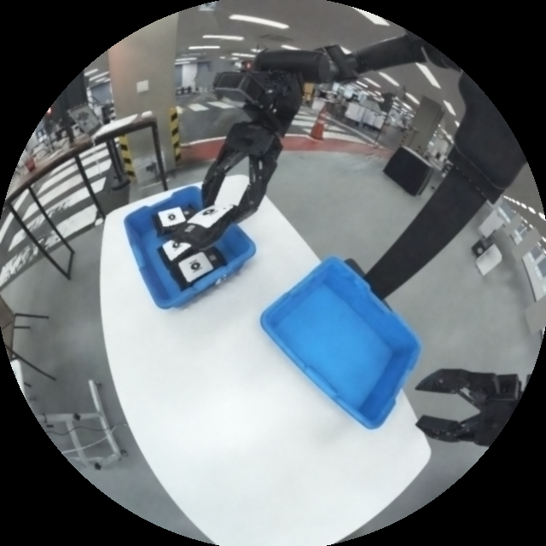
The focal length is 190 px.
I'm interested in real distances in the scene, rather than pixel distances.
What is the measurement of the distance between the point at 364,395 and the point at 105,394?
1.40m

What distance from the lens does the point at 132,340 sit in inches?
12.42

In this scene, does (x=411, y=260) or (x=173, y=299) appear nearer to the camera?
(x=173, y=299)

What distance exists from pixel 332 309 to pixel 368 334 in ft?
0.37

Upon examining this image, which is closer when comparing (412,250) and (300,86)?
(300,86)

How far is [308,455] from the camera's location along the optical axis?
249 mm

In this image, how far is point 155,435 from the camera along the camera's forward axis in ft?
0.73

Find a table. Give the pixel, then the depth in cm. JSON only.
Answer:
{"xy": [95, 398], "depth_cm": 59.0}

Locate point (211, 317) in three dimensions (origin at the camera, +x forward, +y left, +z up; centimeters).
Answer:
(38.1, 13.0, -9.4)

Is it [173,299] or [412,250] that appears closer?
[173,299]

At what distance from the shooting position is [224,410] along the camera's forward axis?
0.28 meters

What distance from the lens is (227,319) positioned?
0.39 m

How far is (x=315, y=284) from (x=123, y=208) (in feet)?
2.25

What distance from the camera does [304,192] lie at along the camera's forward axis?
2054 millimetres

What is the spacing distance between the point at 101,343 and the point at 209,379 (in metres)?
1.20

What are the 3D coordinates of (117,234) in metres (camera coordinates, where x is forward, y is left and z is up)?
(0.451, 0.486, 0.121)

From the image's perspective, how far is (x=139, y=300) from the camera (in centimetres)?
36.6

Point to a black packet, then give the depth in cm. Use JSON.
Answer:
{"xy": [204, 228], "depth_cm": 26.0}

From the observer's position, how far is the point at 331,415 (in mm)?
303
